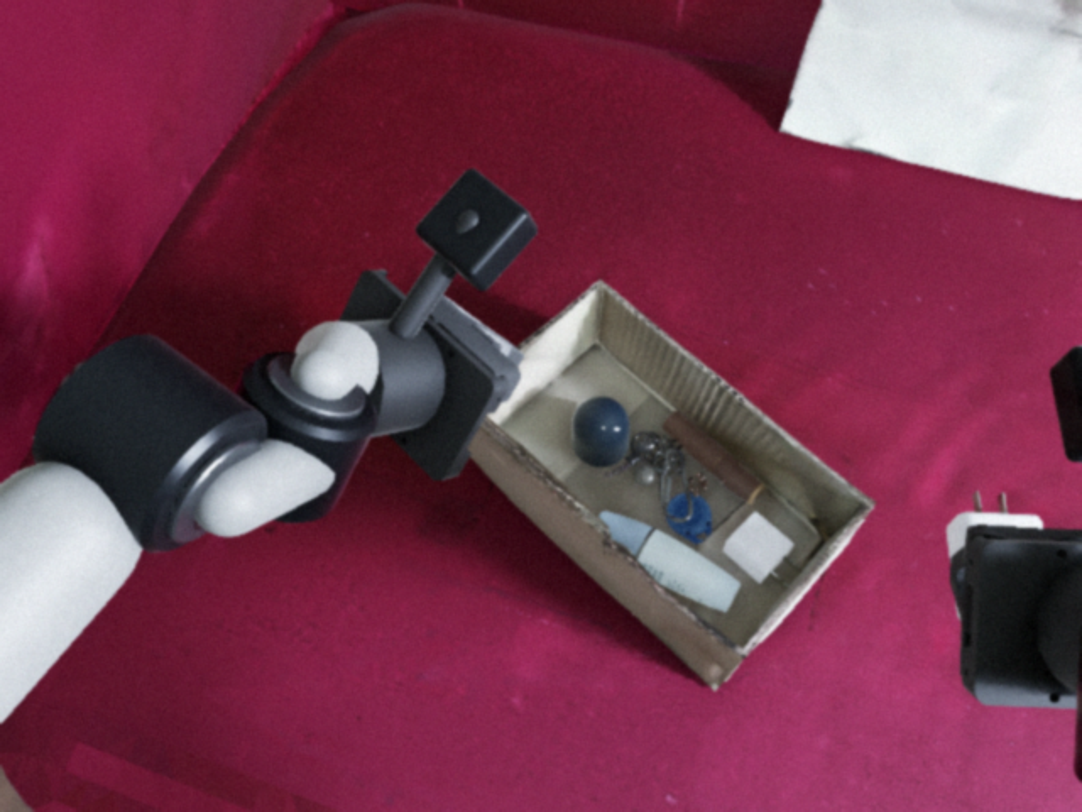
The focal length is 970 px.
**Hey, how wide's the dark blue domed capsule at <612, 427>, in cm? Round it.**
4 centimeters

